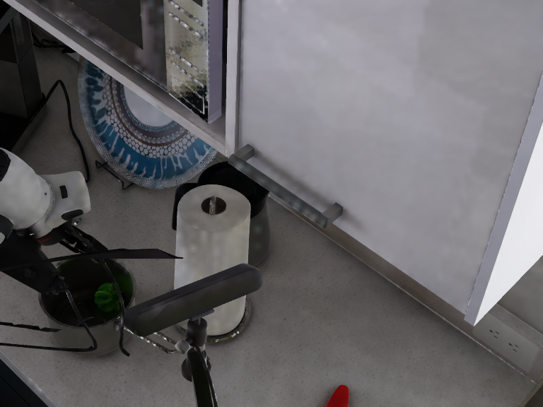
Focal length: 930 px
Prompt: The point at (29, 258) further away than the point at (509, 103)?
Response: Yes

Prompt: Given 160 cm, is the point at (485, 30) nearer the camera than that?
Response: Yes

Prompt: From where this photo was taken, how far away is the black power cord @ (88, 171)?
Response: About 199.6 cm

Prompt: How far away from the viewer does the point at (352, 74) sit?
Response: About 106.9 cm

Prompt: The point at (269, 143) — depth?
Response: About 125.8 cm

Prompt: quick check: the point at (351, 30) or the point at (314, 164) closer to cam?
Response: The point at (351, 30)

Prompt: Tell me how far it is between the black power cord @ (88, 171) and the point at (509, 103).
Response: About 123.9 cm

